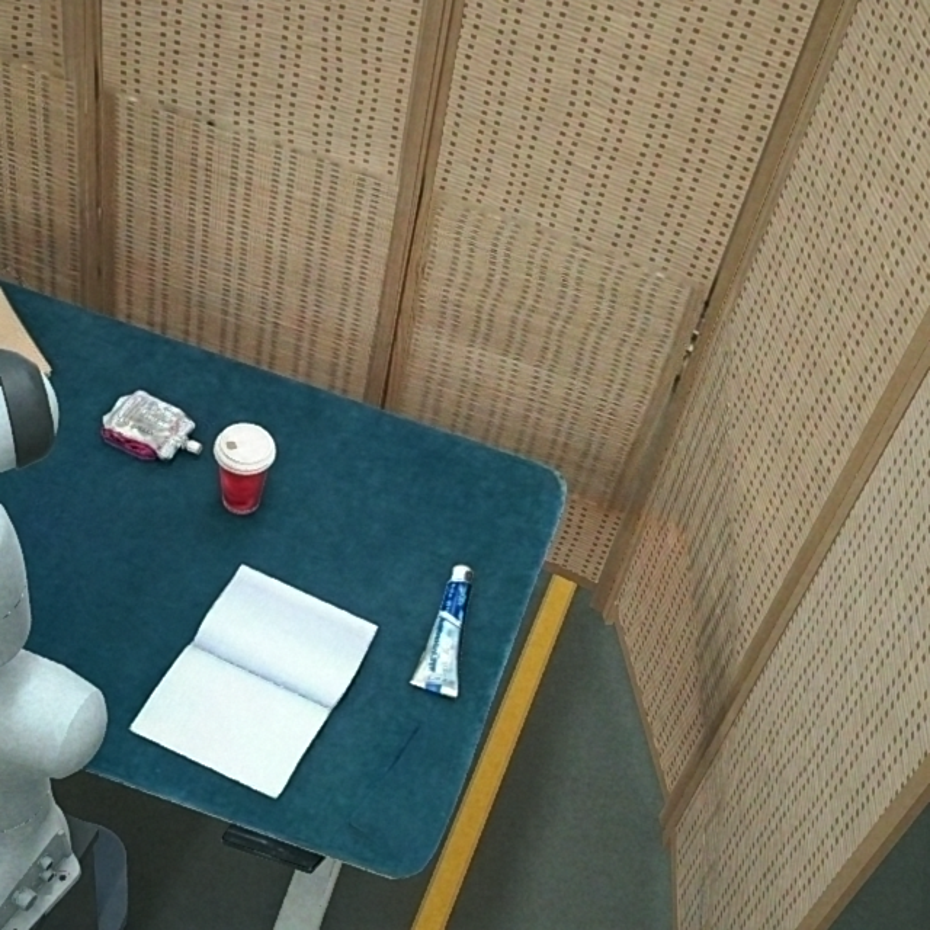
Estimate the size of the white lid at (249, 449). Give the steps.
True size ≈ 8.1 cm
Edge pixels: (213, 449), (274, 449)
Size in the image = 274 − 213 = 61 px
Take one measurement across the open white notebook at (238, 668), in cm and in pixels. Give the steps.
True size ≈ 20.9 cm
Edge pixels: (193, 639), (323, 722)
Size in the image = √((323 − 193)² + (722 − 639)²) = 154 px
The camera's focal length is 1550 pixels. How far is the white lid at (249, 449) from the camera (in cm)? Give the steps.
Depth = focal length × true size ÷ size in the image = 1550 × 8.1 ÷ 61 = 205.8 cm
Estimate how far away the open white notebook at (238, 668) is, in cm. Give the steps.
Depth = focal length × true size ÷ size in the image = 1550 × 20.9 ÷ 154 = 210.4 cm
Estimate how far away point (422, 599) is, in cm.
212.5
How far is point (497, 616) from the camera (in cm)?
212.6
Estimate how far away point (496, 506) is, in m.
2.252
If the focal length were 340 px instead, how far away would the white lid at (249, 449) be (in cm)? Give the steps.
Depth = focal length × true size ÷ size in the image = 340 × 8.1 ÷ 61 = 45.1 cm
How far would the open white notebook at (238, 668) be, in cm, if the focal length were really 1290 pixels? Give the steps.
Depth = focal length × true size ÷ size in the image = 1290 × 20.9 ÷ 154 = 175.1 cm
